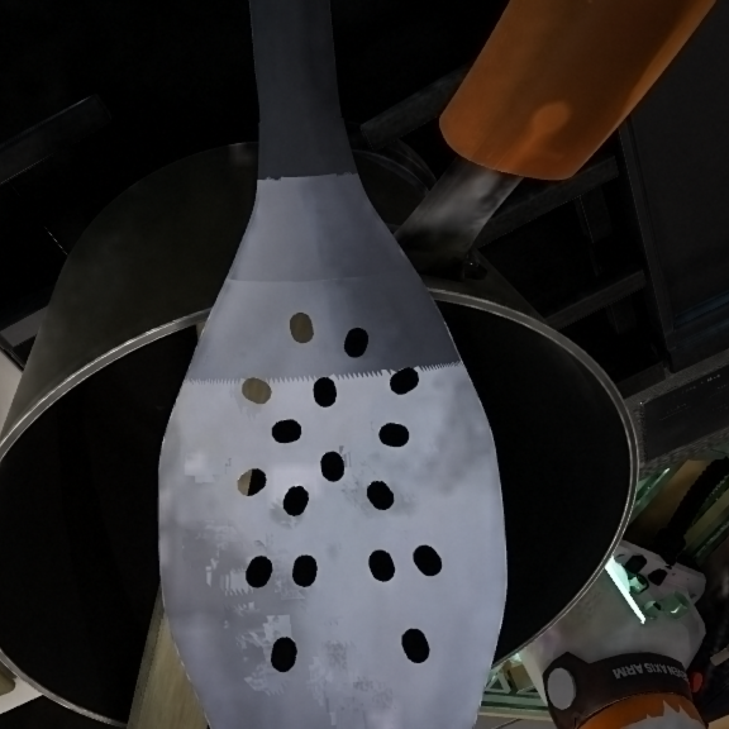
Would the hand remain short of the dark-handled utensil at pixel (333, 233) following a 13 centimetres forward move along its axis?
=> No
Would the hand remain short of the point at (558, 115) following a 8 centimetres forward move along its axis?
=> No
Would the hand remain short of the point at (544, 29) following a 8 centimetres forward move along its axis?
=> No
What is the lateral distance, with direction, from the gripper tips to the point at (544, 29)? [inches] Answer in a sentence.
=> Laterally, the point at (544, 29) lies away from the gripper tips by 1.3 inches right.
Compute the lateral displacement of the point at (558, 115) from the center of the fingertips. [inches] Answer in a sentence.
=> The lateral move that lines the hand up with the point at (558, 115) is 1.5 inches right.
